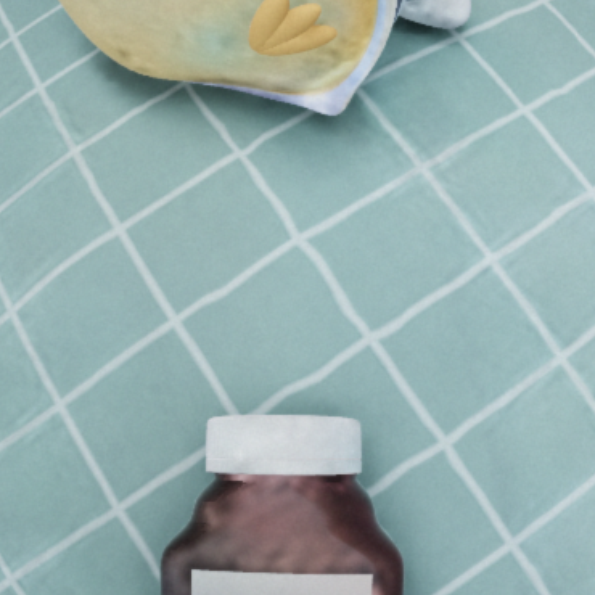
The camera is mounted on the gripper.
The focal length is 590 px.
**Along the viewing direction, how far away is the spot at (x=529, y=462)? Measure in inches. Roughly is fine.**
The camera sees the spot at (x=529, y=462) at a depth of 6 inches.

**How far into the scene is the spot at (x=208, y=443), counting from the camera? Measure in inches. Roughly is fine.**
From the lens, the spot at (x=208, y=443) is about 6 inches away.

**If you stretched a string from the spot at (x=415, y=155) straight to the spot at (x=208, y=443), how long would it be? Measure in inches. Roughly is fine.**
The distance separating the spot at (x=415, y=155) and the spot at (x=208, y=443) is roughly 5 inches.

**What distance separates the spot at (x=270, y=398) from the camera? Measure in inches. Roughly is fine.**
From the lens, the spot at (x=270, y=398) is about 7 inches away.

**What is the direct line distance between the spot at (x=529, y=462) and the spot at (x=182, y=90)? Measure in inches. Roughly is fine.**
Measured in 3D, the distance from the spot at (x=529, y=462) to the spot at (x=182, y=90) is 7 inches.

